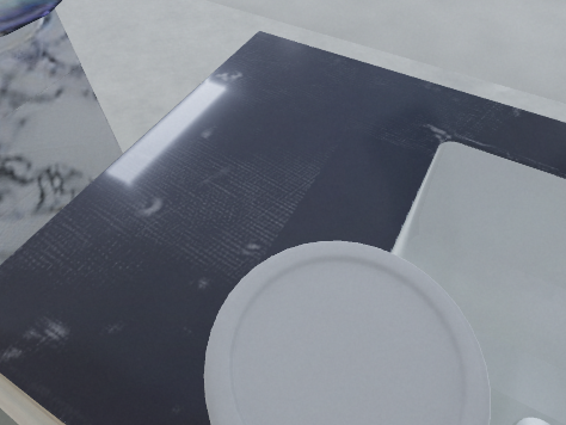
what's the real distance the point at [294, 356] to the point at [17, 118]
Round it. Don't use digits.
eighty-four centimetres
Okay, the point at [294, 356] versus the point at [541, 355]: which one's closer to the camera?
the point at [294, 356]
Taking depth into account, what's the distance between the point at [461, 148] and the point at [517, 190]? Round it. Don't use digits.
eight centimetres
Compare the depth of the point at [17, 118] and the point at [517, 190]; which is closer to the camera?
the point at [517, 190]
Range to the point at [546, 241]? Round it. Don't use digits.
forty-six centimetres
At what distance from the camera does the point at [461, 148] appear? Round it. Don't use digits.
forty-three centimetres
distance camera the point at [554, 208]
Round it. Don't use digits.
forty-two centimetres
